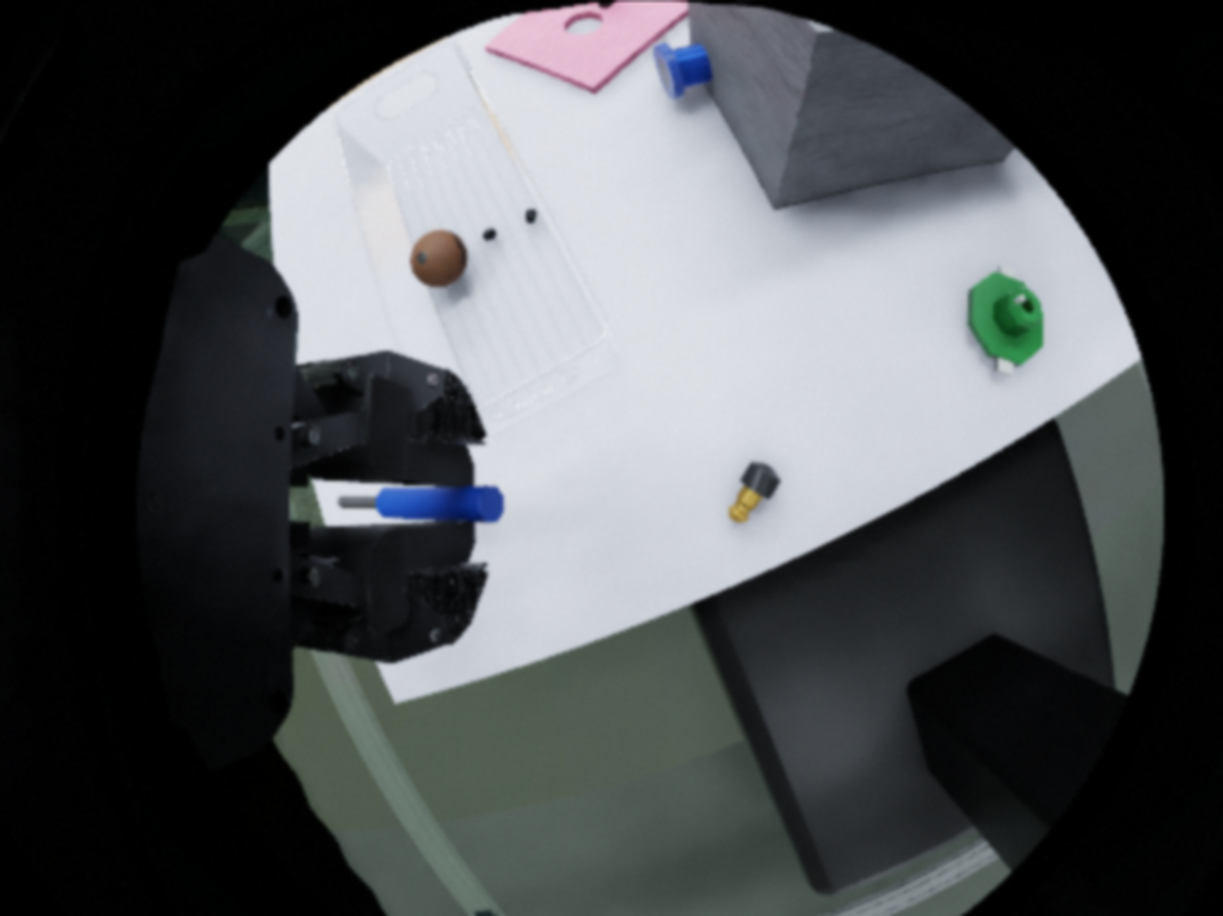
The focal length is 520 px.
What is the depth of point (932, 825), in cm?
51.5
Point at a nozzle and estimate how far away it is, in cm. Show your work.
Position in the image: (759, 484)
Edge pixels: (733, 520), (769, 466)
Size in the image = sqrt((769 - 733)**2 + (520 - 466)**2) = 65 px
Real size ~ 3.5 cm
Distance from the camera = focal length * real size / size in the image = 520 * 3.5 / 65 = 28.0 cm
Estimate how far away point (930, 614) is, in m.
0.55
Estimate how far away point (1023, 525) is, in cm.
54.5
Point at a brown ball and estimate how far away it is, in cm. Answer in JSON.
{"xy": [438, 247], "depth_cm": 26.9}
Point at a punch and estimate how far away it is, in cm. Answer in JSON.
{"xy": [397, 504], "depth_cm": 20.4}
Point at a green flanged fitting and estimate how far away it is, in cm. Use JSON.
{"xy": [1012, 311], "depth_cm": 24.4}
